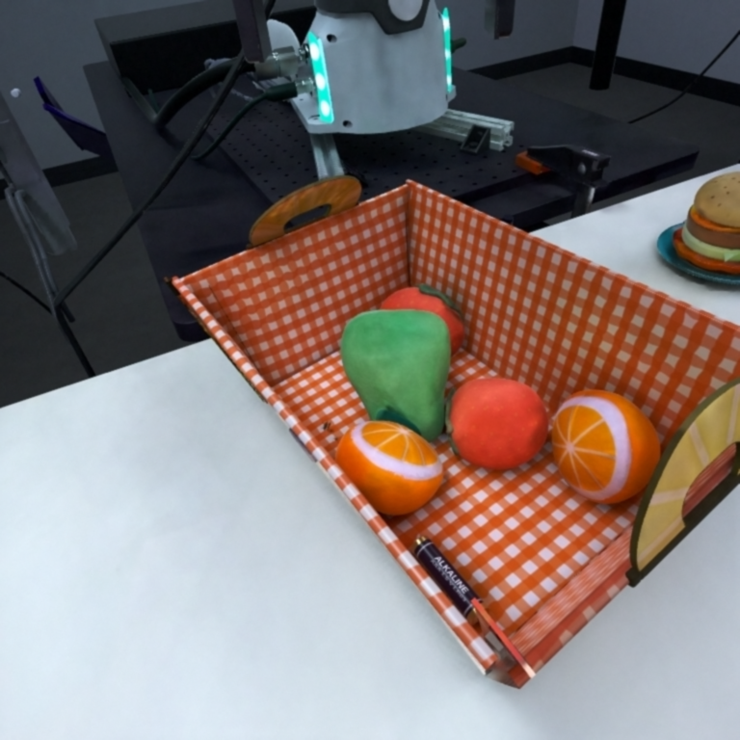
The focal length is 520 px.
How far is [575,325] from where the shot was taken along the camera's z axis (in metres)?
0.28

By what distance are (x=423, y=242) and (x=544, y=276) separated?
10.3 centimetres

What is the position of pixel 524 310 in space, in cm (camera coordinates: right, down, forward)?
(9.2, -3.5, 31.0)

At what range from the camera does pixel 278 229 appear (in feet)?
1.04

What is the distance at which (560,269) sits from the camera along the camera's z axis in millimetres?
281

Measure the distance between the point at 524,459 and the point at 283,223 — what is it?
19.3 cm

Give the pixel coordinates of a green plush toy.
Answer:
(379,352)

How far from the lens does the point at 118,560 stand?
281mm

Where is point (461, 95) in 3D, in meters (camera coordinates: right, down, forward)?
(0.141, -0.424, 0.804)

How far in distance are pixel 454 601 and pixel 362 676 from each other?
2.02 inches

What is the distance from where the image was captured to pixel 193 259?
49.9cm

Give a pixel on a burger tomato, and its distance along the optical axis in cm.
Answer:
(703, 260), 40.5 cm

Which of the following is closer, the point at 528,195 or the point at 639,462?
the point at 639,462

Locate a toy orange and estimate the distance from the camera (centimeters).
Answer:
(585, 430), 25.3 centimeters

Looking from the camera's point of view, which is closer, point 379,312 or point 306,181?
point 379,312

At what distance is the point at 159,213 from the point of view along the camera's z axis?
58.4 centimetres

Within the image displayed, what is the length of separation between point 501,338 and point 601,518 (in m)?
0.12

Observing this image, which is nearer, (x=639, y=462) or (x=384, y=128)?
(x=639, y=462)

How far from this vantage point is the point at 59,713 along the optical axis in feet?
0.75

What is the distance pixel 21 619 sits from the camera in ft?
0.86

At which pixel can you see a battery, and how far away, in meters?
(463,595), 0.232 meters

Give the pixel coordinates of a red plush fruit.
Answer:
[512,419]
